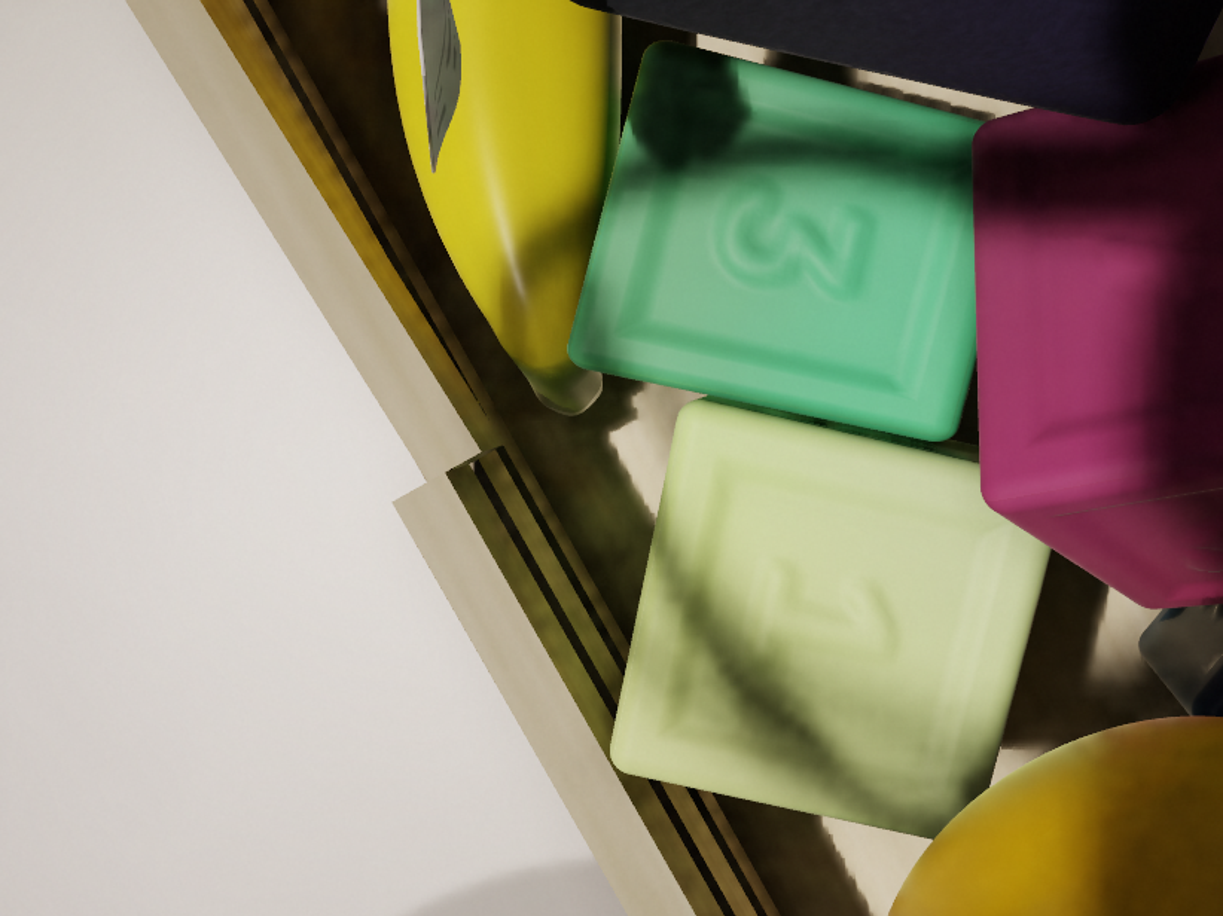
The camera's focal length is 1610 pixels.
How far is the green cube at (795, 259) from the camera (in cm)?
20.9
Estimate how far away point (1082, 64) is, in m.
0.175
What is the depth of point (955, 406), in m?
0.216
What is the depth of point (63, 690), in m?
0.287
